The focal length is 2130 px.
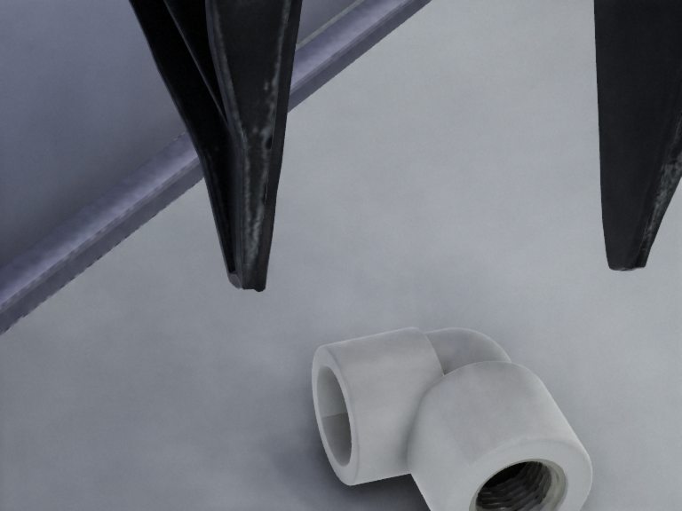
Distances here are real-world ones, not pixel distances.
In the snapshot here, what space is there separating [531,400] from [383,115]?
15.9 cm

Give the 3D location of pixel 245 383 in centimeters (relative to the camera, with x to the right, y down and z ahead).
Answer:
(-2.4, 3.2, 52.7)

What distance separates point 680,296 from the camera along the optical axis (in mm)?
568

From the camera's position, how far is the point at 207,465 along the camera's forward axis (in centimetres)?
50.5

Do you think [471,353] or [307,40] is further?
[307,40]

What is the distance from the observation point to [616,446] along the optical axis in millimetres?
523

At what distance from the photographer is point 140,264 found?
1.827ft

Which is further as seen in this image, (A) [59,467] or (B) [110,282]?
(B) [110,282]

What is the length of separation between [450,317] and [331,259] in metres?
0.037

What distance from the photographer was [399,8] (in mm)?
681

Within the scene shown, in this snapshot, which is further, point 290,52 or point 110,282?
point 110,282

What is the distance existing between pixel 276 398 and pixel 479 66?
0.520ft

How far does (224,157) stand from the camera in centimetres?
46.6

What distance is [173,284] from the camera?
55.2 cm

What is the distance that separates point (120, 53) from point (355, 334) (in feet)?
0.434

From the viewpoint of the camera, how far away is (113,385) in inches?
20.56

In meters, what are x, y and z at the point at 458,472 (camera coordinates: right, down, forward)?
(0.026, 0.048, 0.468)
